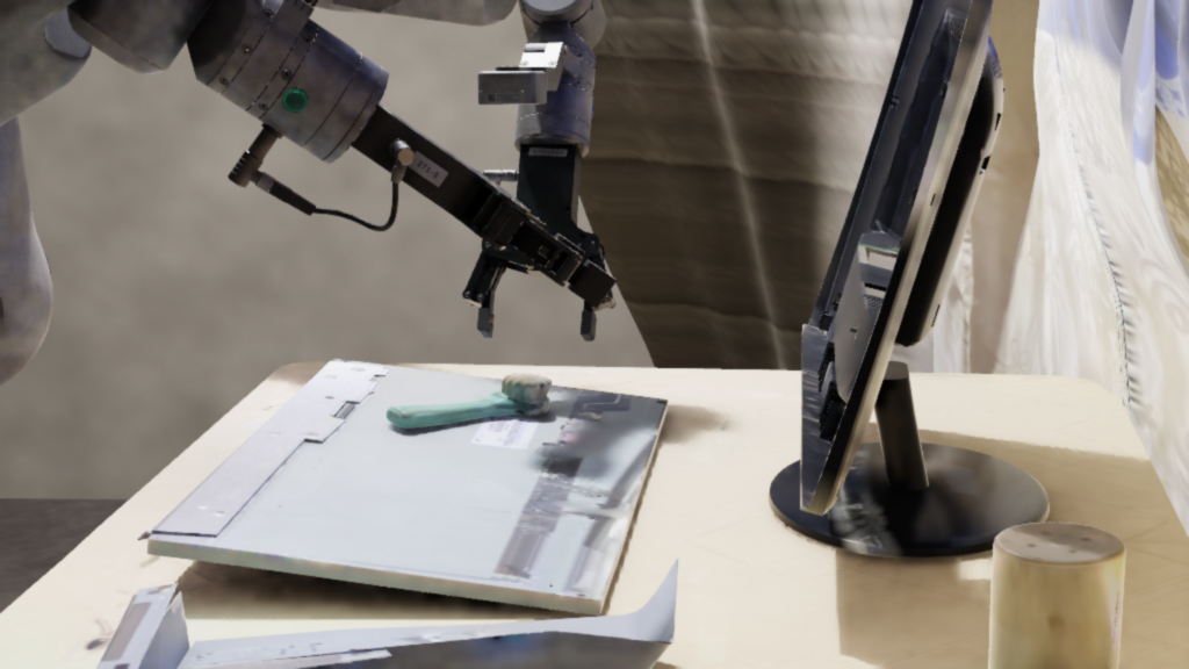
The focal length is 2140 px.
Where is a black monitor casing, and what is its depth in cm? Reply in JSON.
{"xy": [838, 379], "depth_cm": 132.0}
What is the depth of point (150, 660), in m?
1.093
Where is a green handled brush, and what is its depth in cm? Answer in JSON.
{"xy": [520, 390], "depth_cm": 156.7}
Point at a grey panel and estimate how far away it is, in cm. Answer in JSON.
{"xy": [308, 481], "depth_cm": 137.3}
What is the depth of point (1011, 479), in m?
1.431
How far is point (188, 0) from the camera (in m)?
1.043
